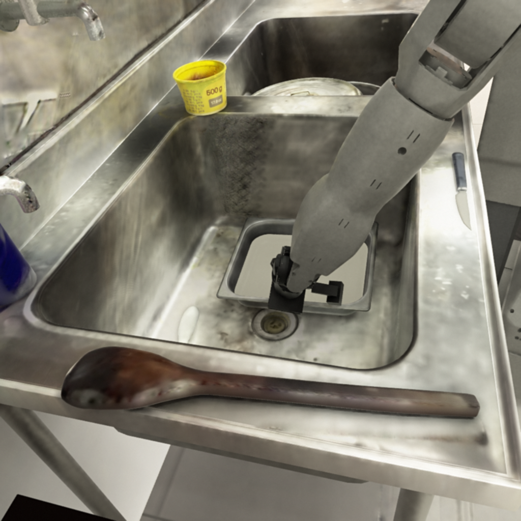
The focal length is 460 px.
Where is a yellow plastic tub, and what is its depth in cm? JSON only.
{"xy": [192, 77], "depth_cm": 108.6}
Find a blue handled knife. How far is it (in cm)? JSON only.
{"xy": [462, 195], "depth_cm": 72.1}
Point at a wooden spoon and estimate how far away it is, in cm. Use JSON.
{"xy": [151, 372], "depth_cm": 51.1}
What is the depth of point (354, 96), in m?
1.04
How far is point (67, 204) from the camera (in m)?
0.84
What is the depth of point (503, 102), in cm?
102.4
